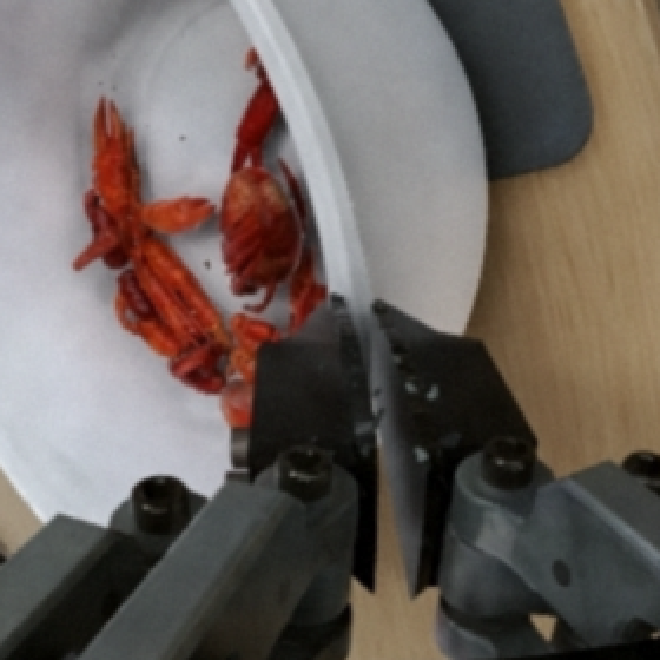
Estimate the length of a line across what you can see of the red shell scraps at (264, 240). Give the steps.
Actual size ~ 4.1 cm
Edge pixels: (255, 167), (272, 298)
Size in the image = sqrt((272 - 255)**2 + (298 - 167)**2) = 132 px
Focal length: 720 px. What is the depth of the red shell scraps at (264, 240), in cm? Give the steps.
Distance from the camera = focal length * actual size / size in the image = 720 * 4.1 / 132 = 22.4 cm
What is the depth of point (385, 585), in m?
0.275
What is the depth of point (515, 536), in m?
0.058
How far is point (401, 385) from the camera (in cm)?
8.2
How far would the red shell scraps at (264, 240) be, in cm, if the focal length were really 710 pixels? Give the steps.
Distance from the camera = focal length * actual size / size in the image = 710 * 4.1 / 132 = 22.1 cm
